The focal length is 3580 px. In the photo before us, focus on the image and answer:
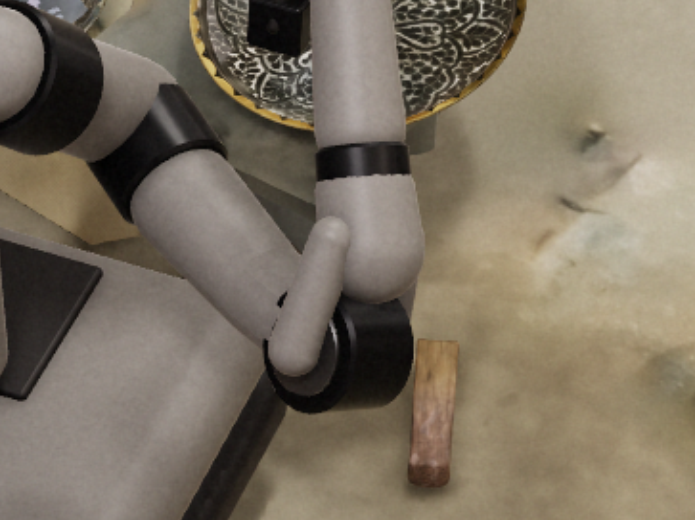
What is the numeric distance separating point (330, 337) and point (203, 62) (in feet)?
1.964

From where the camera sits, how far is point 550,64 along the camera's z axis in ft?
10.908

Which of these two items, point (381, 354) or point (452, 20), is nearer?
point (381, 354)

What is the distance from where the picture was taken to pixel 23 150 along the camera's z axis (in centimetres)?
244.1

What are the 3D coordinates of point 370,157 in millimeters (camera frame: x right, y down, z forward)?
(15, -68, 2376)

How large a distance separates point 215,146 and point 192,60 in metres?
0.479

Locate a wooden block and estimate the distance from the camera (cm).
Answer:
[439, 431], 296.8 cm

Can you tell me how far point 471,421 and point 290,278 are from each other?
61.6cm

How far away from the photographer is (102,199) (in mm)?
3195

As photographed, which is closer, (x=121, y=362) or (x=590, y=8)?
(x=121, y=362)

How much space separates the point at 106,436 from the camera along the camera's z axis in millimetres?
2732

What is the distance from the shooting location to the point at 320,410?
2397 millimetres

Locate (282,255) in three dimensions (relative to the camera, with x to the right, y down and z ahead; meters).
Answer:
(-0.044, -0.003, 2.450)

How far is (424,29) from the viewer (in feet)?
9.746

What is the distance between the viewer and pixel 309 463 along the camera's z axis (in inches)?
117.47

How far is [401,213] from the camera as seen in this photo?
2378mm

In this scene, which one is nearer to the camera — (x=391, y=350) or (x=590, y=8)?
(x=391, y=350)

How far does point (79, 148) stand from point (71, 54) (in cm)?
9.8
